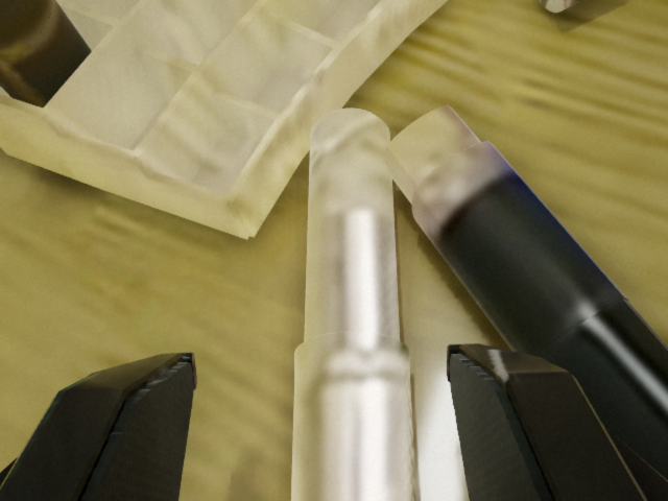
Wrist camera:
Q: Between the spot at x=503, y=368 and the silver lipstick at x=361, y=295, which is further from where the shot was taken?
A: silver lipstick at x=361, y=295
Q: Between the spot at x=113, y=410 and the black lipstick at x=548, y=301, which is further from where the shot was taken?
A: black lipstick at x=548, y=301
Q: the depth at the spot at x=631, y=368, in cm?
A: 11.0
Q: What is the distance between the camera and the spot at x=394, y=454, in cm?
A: 11.3
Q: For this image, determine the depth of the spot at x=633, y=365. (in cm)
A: 11.0
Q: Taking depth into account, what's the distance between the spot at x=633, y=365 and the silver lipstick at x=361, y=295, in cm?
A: 4.5
